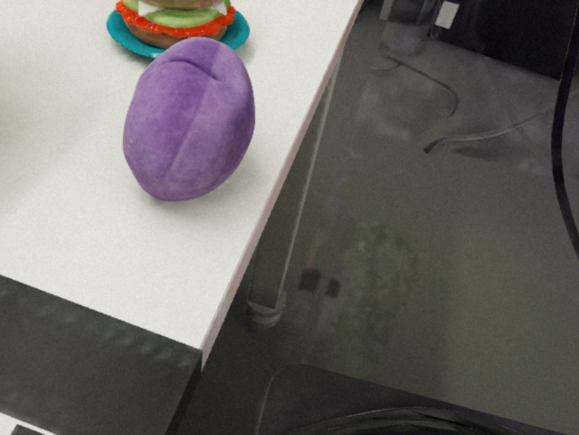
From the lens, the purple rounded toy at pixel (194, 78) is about 235 mm away.
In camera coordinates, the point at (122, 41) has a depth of 343 mm.
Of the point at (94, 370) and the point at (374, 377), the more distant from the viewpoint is the point at (374, 377).
